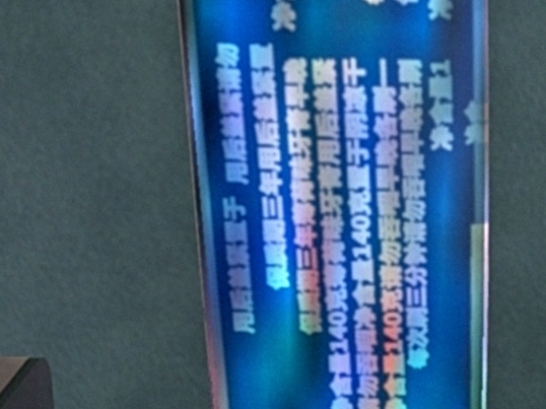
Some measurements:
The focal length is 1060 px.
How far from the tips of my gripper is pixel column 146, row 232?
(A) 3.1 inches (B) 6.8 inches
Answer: A
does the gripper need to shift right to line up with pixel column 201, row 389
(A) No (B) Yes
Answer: A
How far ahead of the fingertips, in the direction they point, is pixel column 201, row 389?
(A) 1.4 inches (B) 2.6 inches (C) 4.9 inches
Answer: B
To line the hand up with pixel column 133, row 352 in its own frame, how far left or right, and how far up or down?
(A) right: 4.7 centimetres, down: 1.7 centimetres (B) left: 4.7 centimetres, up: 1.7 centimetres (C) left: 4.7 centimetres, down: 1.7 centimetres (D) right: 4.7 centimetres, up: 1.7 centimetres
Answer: C
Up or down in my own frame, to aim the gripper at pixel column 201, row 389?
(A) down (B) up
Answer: A
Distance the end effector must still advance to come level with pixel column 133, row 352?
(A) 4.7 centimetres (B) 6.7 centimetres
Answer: B
